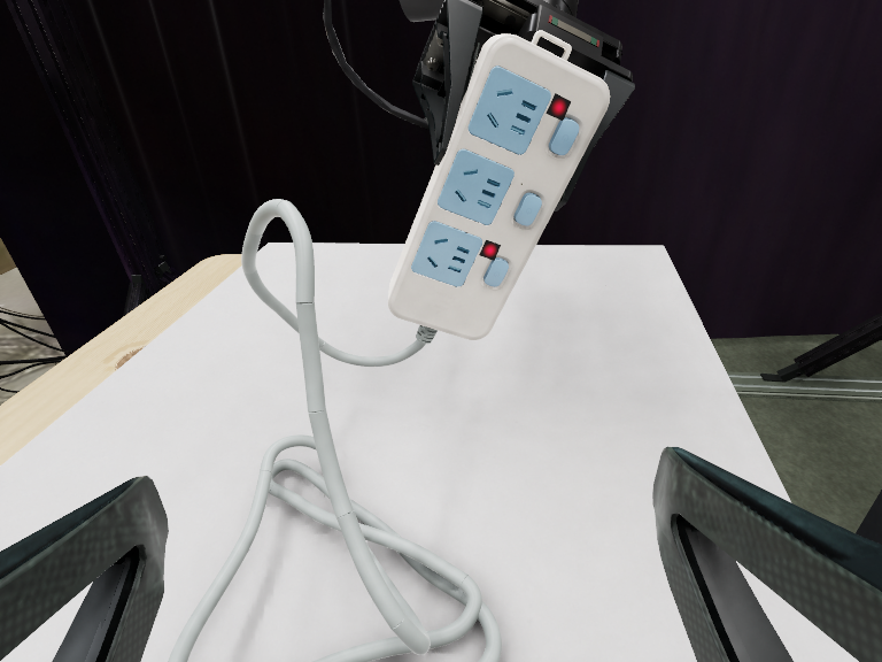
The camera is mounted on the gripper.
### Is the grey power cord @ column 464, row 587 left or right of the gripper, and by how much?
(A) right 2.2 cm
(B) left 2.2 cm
A

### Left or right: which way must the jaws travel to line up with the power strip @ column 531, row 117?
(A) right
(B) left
A

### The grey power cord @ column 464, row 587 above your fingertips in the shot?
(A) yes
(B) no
B

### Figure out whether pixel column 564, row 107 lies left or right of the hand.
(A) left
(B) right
B

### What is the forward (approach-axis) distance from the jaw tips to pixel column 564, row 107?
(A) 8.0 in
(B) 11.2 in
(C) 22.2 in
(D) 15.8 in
A

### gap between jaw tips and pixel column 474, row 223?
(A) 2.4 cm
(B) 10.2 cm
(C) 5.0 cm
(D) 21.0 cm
D

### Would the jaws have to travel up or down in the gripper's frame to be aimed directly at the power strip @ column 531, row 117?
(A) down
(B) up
B

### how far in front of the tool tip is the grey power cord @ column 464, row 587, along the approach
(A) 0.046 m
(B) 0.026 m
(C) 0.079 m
C

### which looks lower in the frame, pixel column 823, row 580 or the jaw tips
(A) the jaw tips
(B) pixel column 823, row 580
B

